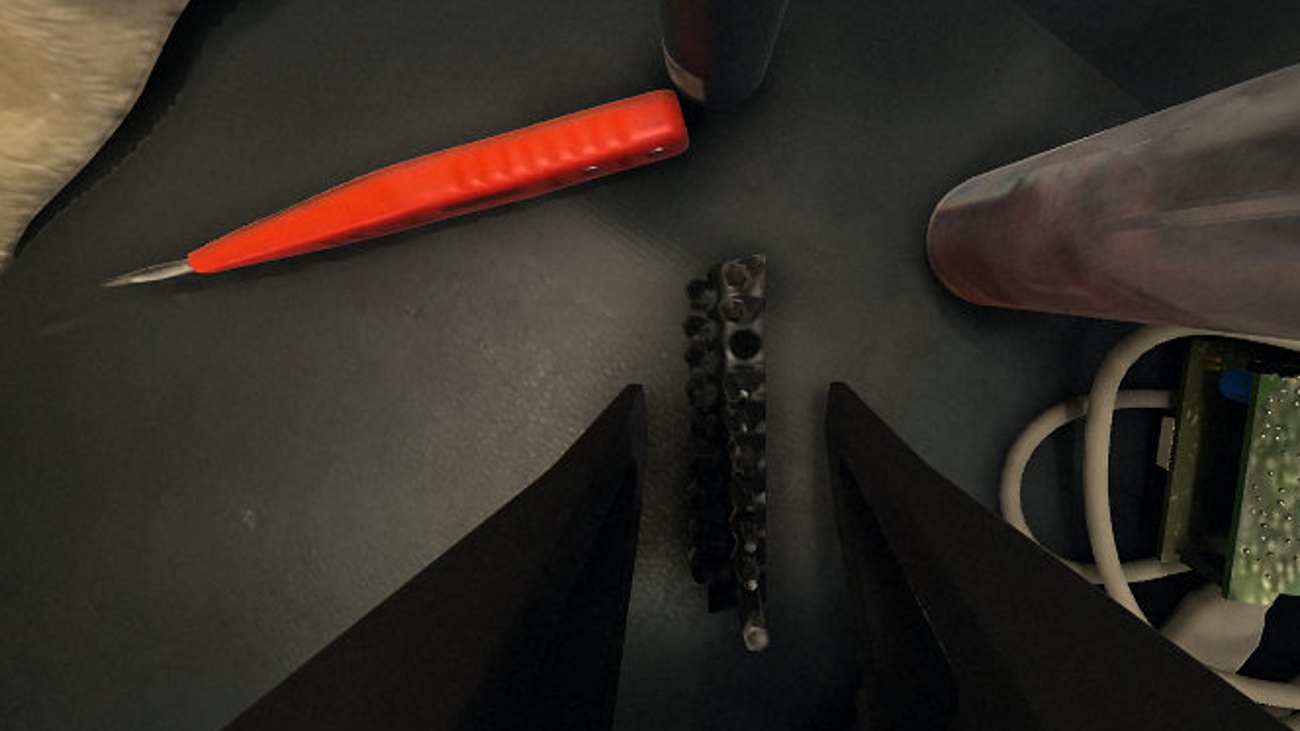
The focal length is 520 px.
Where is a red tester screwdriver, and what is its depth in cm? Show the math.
Location: (578, 147)
Edges: (99, 283), (682, 118)
Apparent size = sqrt((682 - 99)^2 + (283 - 118)^2) = 606 px
True size: about 13.6 cm
Distance = focal length * true size / apparent size = 520 * 13.6 / 606 = 11.7 cm
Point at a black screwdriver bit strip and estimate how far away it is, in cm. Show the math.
Location: (733, 389)
Edges: (722, 263), (728, 609)
Apparent size = sqrt((728 - 722)^2 + (609 - 263)^2) = 346 px
True size: about 8.3 cm
Distance = focal length * true size / apparent size = 520 * 8.3 / 346 = 12.5 cm
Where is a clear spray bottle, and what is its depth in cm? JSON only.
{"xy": [1297, 161], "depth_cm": 5.0}
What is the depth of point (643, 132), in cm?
11.2
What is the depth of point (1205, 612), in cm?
12.9
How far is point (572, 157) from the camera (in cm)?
11.2
